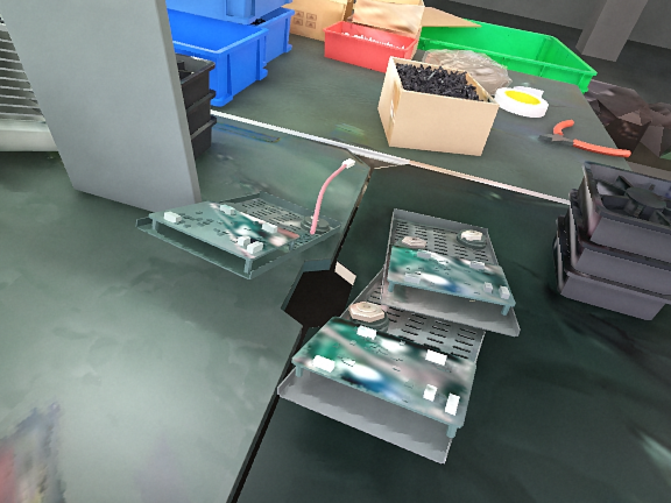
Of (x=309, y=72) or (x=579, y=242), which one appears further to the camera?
(x=309, y=72)

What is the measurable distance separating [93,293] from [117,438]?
0.134 m

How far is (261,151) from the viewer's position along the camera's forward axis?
58.5cm

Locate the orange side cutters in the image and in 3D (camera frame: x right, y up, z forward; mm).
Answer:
(605, 151), at (500, 184, 764)

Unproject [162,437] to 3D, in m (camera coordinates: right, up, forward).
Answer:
(-0.110, -0.119, 0.274)

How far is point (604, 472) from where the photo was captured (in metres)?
0.293

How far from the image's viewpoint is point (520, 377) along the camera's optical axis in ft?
1.139

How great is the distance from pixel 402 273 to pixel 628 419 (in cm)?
21.4

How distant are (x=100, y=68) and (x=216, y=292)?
208mm

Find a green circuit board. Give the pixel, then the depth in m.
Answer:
(480, 282), 0.352 m

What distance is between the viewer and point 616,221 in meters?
0.376

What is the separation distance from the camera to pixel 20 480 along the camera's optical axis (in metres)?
0.246

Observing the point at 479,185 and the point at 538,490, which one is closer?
the point at 538,490

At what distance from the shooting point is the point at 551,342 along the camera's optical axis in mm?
382

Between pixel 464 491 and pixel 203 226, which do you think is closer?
pixel 464 491

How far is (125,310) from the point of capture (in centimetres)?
34.8

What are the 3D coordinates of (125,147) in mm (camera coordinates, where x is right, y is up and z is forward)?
(-196, 97, 401)

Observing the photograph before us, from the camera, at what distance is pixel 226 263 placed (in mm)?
318

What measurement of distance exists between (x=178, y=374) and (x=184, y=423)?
39 mm
